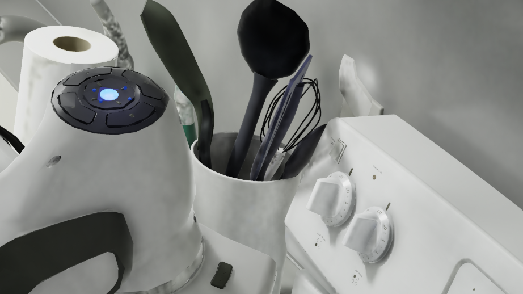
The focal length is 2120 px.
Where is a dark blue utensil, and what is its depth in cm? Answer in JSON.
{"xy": [274, 131], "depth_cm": 211.1}
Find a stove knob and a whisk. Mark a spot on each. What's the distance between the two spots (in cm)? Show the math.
Stove knob: pixel (341, 190), depth: about 206.5 cm
Whisk: pixel (278, 157), depth: about 220.3 cm
Offset in the image plane: about 6.8 cm
Depth offset = 220.3 - 206.5 = 13.8 cm
Total distance = sqrt(offset in the image plane^2 + depth offset^2) = sqrt(6.8^2 + 13.8^2) = 15.4 cm
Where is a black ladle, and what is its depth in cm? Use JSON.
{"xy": [271, 51], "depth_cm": 217.5}
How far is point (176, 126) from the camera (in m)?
1.27
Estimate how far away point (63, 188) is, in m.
1.25
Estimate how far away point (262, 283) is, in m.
1.36
